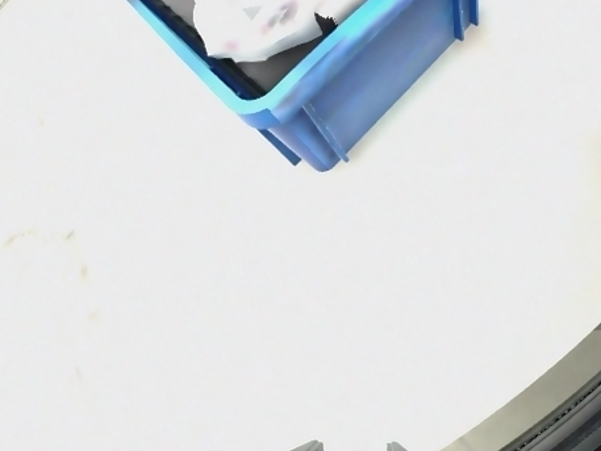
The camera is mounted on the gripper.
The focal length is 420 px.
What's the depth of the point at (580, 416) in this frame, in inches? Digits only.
5.1
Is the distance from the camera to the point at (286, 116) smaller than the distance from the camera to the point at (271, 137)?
Yes
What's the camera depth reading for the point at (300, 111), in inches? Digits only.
7.2
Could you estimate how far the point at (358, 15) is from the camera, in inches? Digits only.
6.2
